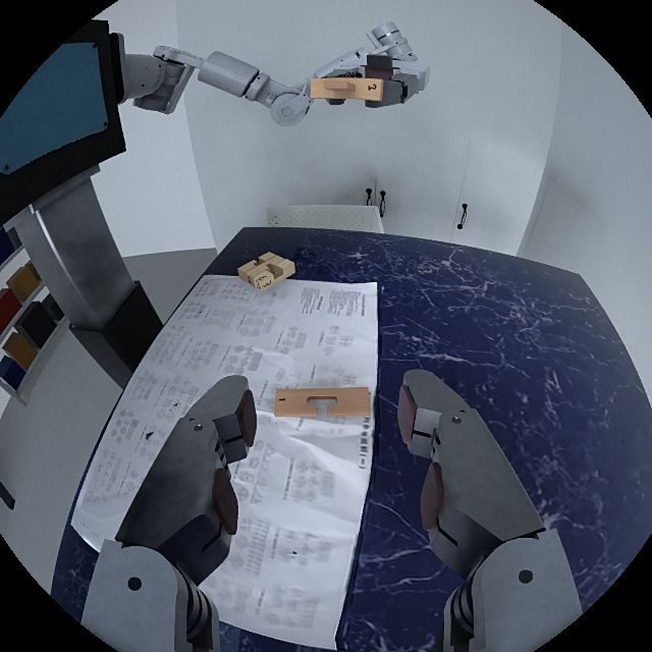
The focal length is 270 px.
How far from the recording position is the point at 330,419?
9.48 inches

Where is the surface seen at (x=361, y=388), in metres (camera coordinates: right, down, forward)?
(0.034, 0.061, 0.255)

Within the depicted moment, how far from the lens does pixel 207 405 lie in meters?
0.13

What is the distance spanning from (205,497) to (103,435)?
10.40 inches

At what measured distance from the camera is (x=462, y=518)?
63mm

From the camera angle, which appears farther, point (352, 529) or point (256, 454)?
point (256, 454)

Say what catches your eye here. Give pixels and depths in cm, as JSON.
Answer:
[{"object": "light wood puzzle block", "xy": [285, 269], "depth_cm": 38.8}]

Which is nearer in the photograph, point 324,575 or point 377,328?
point 324,575

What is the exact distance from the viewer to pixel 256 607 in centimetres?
11.8

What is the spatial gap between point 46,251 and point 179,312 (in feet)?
0.84

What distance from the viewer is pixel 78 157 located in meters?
0.21

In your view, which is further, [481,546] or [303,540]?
[303,540]

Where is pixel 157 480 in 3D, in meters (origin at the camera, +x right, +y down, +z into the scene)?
(-0.065, 0.060, 0.076)

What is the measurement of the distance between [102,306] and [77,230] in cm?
13.7

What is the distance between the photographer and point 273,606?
0.395ft

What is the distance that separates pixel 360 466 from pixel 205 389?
0.583 feet

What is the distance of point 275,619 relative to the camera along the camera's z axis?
0.365 ft

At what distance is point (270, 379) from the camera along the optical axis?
0.28 meters
